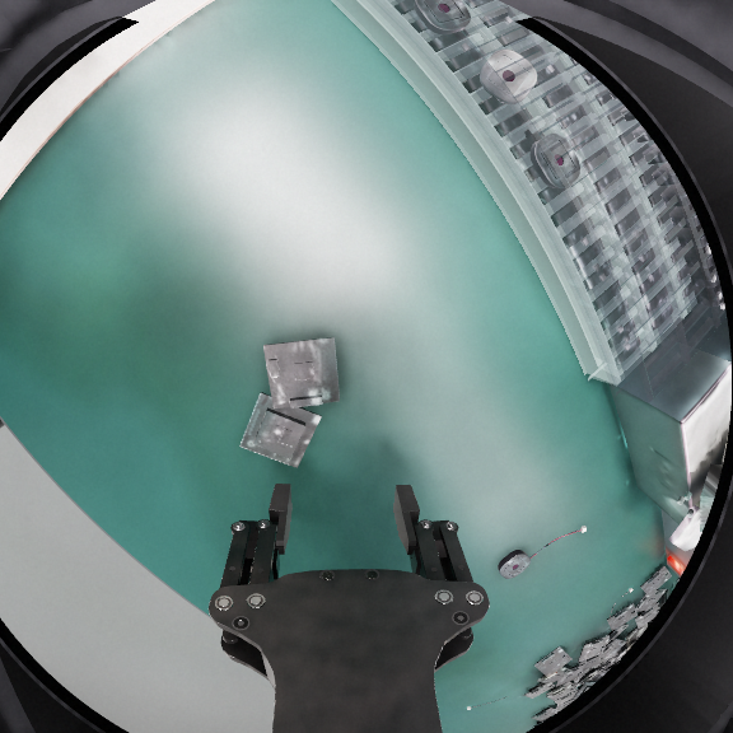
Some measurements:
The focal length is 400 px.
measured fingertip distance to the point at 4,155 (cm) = 29.4
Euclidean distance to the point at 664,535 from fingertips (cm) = 38.6
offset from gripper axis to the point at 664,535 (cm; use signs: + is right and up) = [35.1, -14.8]
